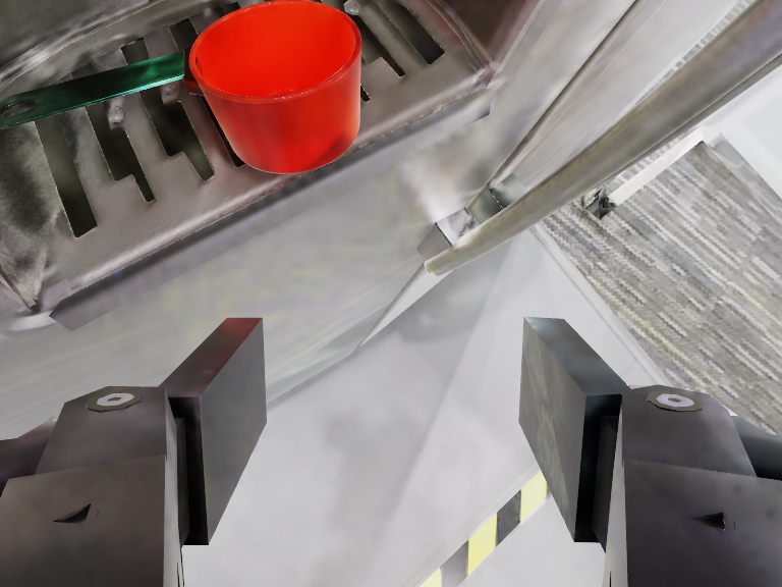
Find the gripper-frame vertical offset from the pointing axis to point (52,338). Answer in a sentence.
The TCP, moving up or down in gripper coordinates to center on point (52,338), needs to go 38 mm down.
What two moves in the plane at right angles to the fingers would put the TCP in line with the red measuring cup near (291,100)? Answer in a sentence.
It needs 32 mm to the left and 52 mm up.
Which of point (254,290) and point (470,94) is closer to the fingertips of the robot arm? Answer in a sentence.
Point (470,94) is nearest.
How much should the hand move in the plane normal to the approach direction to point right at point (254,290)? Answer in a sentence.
The sideways and vertical offset from the gripper's axis to point (254,290) is 80 mm to the left and 48 mm down.
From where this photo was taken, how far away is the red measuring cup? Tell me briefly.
206 mm.
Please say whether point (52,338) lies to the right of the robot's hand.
No.
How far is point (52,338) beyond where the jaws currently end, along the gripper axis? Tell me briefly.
132 mm along the approach axis.
